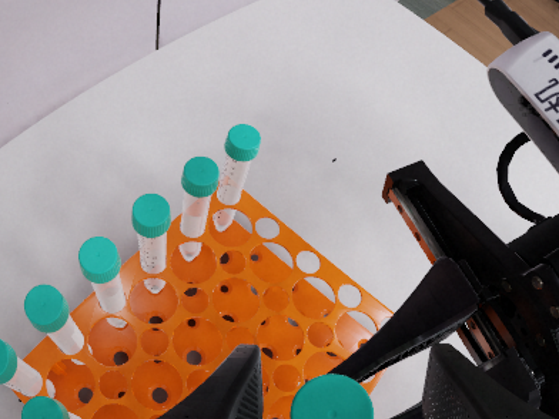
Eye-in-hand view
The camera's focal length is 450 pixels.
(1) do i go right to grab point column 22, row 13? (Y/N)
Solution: N
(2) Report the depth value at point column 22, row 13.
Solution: 0.261 m
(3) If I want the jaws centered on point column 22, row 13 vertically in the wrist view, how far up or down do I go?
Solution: 0.152 m up
